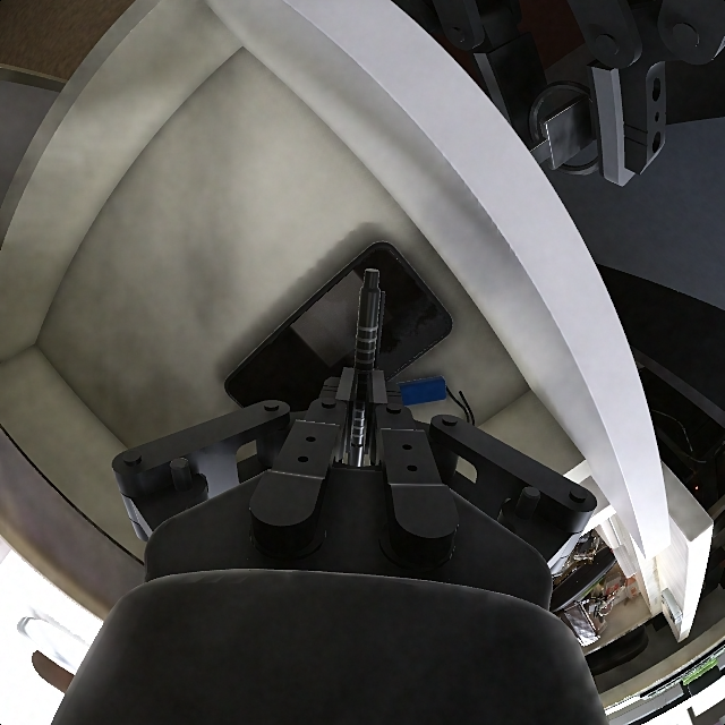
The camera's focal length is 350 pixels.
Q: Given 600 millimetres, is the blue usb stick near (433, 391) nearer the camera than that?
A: Yes.
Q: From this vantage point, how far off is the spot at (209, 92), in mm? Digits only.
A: 169
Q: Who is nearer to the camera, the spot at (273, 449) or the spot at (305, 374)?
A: spot at (273, 449)
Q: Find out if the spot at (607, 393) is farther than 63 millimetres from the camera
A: Yes.
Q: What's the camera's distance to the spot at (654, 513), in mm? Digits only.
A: 103
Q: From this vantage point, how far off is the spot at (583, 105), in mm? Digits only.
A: 65
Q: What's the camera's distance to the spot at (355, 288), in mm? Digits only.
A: 213
